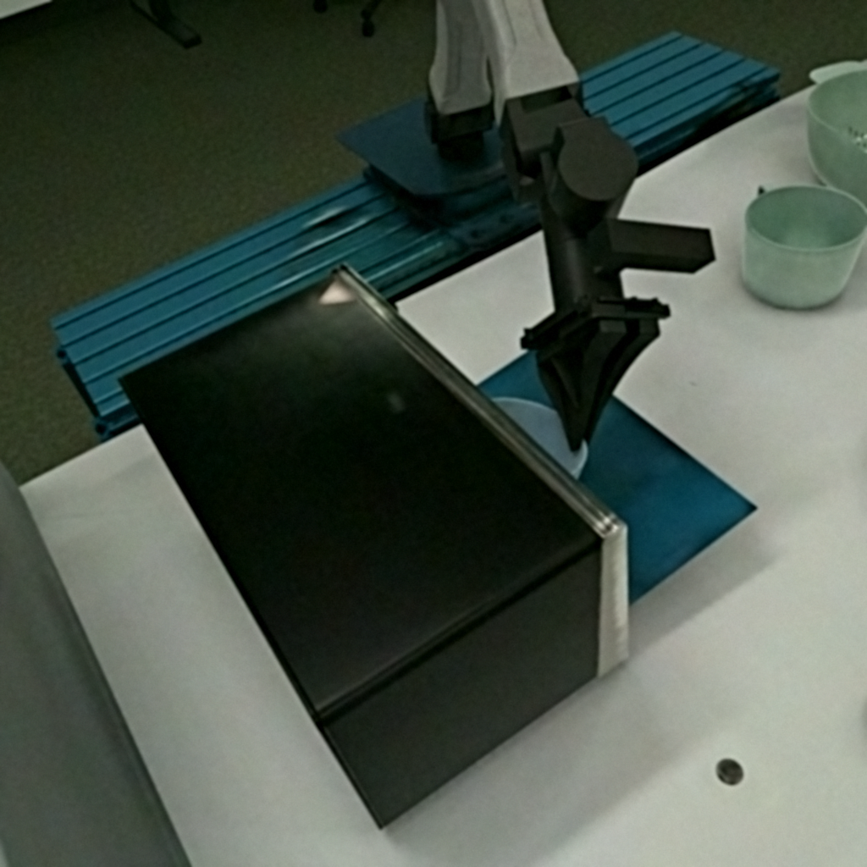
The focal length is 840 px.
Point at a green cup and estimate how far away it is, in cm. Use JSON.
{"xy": [784, 251], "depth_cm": 87.6}
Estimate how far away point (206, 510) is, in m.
0.58
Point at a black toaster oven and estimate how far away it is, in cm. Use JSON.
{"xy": [447, 597], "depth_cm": 50.5}
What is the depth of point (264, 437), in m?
0.62
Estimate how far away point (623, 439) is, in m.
0.76
